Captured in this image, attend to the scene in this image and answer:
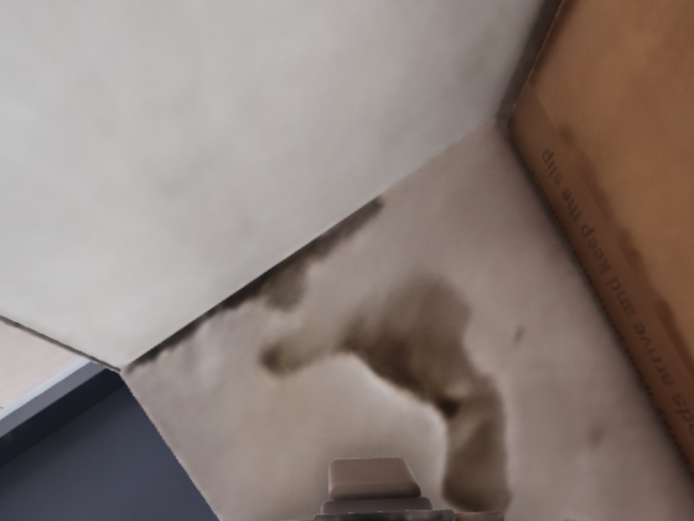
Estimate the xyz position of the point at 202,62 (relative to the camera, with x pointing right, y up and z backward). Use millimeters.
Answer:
(-23, 30, -79)

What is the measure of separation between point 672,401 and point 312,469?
0.341 ft

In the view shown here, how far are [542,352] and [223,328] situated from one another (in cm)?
9.9

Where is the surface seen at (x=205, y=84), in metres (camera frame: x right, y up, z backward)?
(-0.023, 0.027, -0.082)

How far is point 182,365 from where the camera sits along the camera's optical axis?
0.13 metres

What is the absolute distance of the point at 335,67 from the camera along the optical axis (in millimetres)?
100

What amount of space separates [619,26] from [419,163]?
64 millimetres

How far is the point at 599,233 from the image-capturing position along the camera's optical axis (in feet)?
0.44

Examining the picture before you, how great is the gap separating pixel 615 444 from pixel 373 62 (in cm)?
12.1

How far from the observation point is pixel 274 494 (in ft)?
0.37

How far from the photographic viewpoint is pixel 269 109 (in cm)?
9.6

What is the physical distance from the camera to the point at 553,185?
15.2 cm

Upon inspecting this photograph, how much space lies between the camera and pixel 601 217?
132 millimetres

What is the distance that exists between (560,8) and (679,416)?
0.12 metres

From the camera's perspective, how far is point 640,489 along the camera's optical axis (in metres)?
0.12

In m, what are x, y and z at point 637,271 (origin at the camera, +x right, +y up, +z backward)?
(0.081, -0.005, -0.122)

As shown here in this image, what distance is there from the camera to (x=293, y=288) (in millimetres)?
142

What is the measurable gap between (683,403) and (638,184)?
61 millimetres
